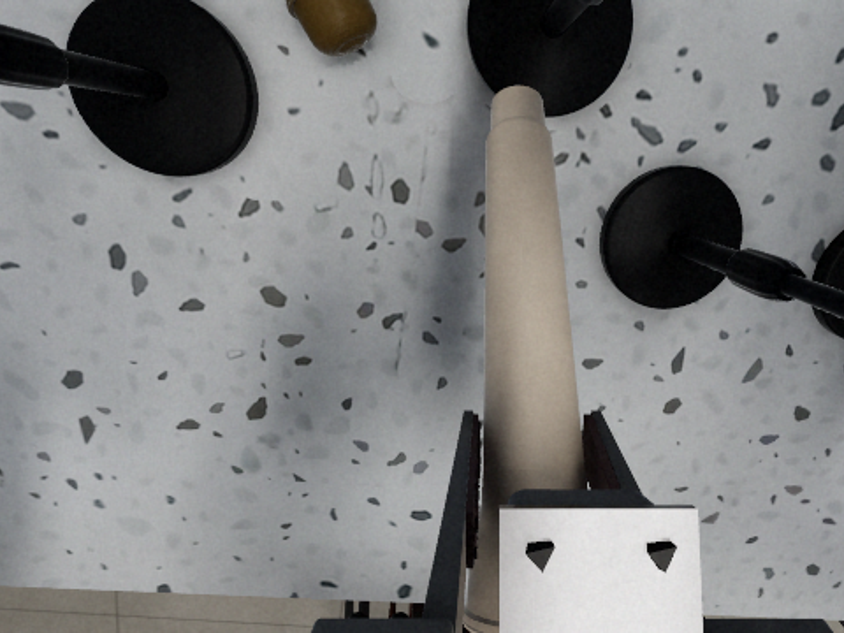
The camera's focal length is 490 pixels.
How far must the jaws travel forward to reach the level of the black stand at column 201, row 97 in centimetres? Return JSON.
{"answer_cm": 18.5}
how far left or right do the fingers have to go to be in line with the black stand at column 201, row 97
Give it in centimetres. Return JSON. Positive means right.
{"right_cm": -20.4}
